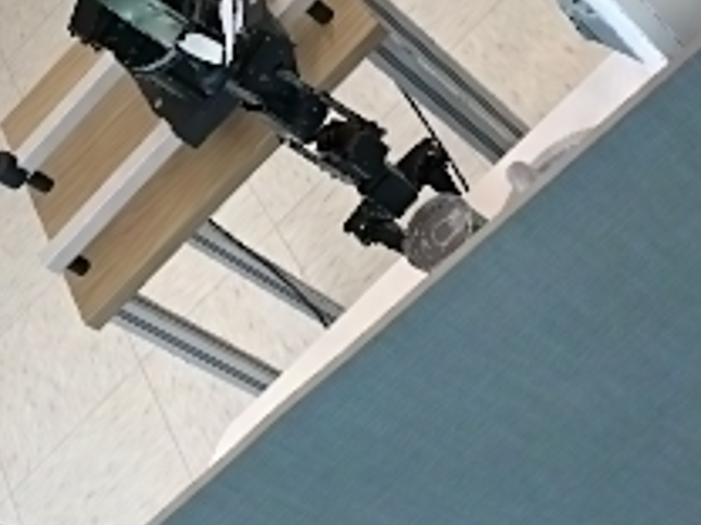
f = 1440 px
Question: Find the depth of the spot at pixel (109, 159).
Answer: 145.9 cm

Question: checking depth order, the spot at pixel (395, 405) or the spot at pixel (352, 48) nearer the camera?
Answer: the spot at pixel (395, 405)

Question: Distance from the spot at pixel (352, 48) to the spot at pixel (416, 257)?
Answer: 23.7 cm

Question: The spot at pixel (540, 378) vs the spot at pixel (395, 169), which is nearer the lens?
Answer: the spot at pixel (540, 378)

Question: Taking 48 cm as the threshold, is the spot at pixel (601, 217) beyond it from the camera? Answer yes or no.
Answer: yes

